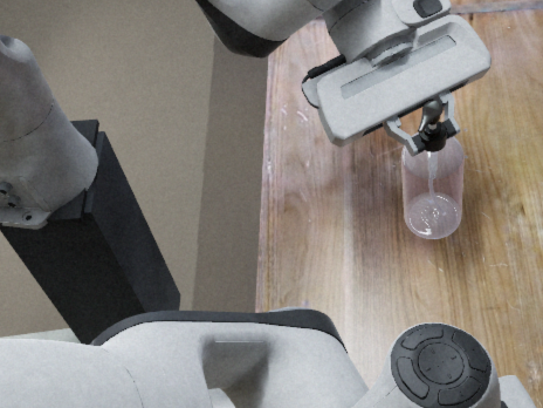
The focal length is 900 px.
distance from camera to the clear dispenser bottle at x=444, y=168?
Approx. 38.7 inches.
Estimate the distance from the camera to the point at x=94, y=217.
Approx. 48.5 inches.
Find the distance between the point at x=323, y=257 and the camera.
Approx. 44.3 inches.
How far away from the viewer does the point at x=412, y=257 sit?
Approx. 43.6 inches.
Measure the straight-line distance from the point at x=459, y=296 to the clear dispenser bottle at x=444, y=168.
Approx. 6.9 inches.
